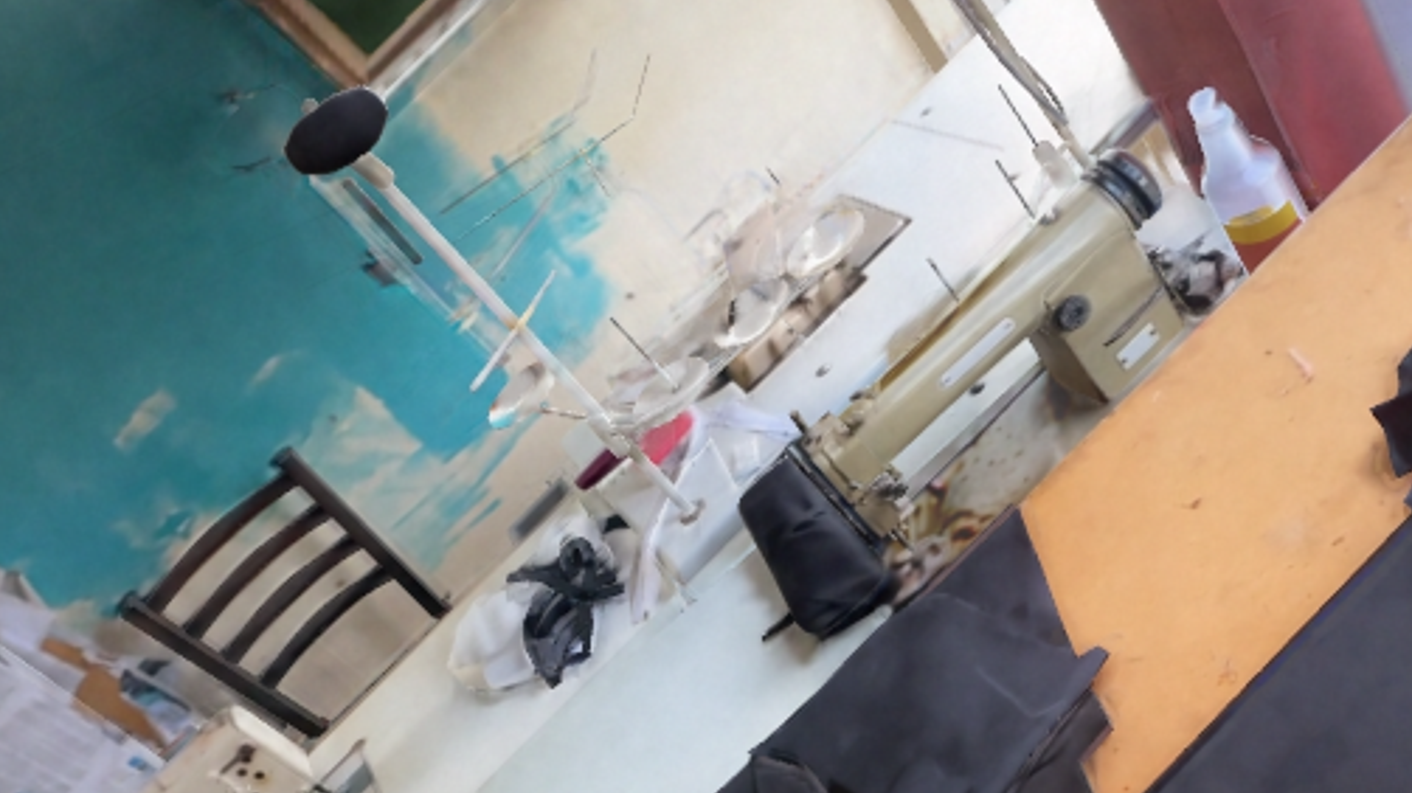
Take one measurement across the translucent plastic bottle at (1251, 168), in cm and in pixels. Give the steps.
True size ≈ 8.4 cm
Opposite edges: (1204, 193), (1280, 154)
Apparent size = sqrt((1280 - 1204)^2 + (193 - 154)^2) = 85 px
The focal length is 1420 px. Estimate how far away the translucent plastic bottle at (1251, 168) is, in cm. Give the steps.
Depth = focal length * true size / apparent size = 1420 * 8.4 / 85 = 140.3 cm
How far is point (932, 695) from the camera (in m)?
1.232
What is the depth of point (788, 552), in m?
1.683
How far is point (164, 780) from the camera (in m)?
1.963
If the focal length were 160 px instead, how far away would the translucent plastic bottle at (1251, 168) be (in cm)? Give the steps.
Depth = focal length * true size / apparent size = 160 * 8.4 / 85 = 15.8 cm
